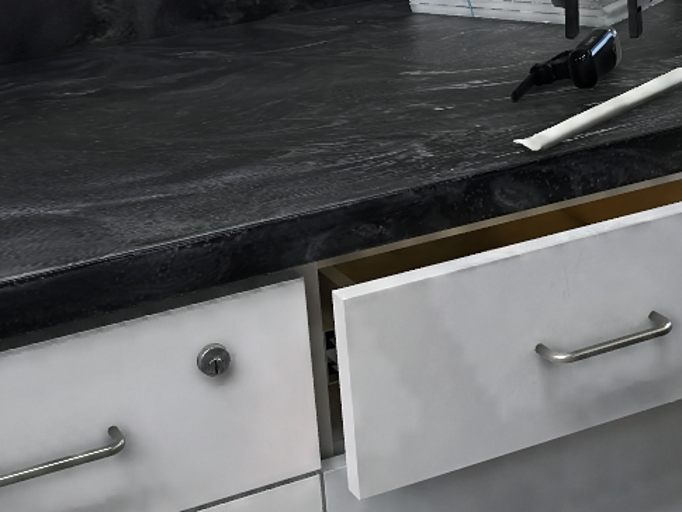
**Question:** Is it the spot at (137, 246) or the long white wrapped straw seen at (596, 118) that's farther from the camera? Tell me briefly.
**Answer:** The long white wrapped straw seen at (596, 118) lies farther out.

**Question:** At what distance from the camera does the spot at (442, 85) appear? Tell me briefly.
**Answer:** Close to 132.7 centimetres.

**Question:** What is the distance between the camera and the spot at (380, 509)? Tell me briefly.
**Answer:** Estimated at 115.7 centimetres.

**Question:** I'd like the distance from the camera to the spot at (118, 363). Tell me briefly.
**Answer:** About 102.1 centimetres.

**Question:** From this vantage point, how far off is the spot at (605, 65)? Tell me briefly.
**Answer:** The depth is 129.0 centimetres.

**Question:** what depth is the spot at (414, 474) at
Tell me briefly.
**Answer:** 109.2 centimetres from the camera.

